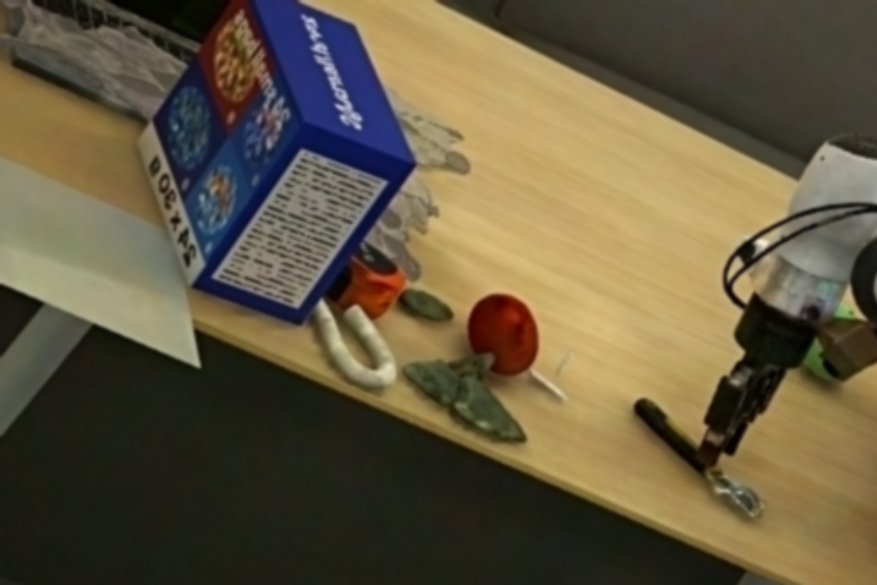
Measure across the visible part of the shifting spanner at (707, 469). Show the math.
Physical span ≈ 16.8 cm
Endpoints: (634, 404), (760, 516)
Span in the image = √((760 - 634)² + (516 - 404)²) = 169 px
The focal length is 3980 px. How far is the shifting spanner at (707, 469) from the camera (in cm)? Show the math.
Distance = focal length · physical span / span in the image = 3980 · 16.8 / 169 = 395.6 cm
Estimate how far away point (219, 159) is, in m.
3.621
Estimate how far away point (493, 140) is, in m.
4.270
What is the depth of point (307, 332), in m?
3.671
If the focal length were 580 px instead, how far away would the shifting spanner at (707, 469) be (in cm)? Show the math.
Distance = focal length · physical span / span in the image = 580 · 16.8 / 169 = 57.7 cm
